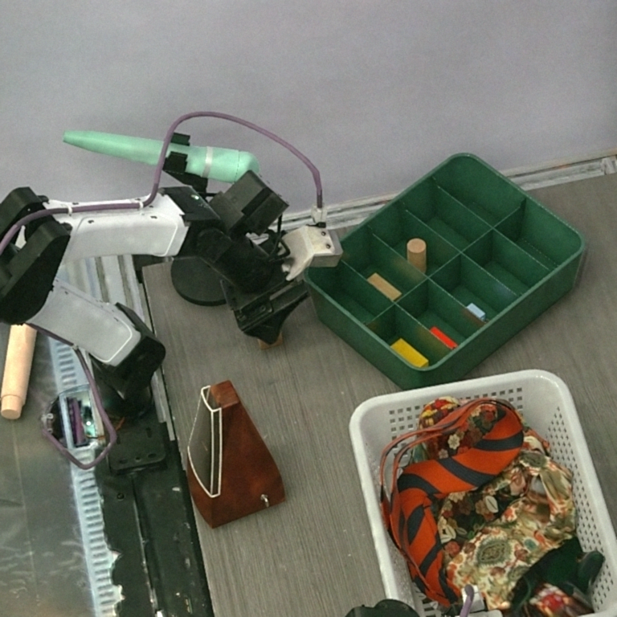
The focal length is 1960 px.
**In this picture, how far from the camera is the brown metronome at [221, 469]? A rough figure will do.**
approximately 230 cm

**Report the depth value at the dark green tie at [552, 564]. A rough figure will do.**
approximately 225 cm

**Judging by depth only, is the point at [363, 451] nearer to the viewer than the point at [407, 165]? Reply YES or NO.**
YES

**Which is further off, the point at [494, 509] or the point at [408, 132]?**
the point at [408, 132]

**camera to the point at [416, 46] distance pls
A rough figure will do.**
approximately 255 cm

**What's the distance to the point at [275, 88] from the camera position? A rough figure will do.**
approximately 255 cm

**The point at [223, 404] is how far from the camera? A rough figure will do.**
approximately 224 cm

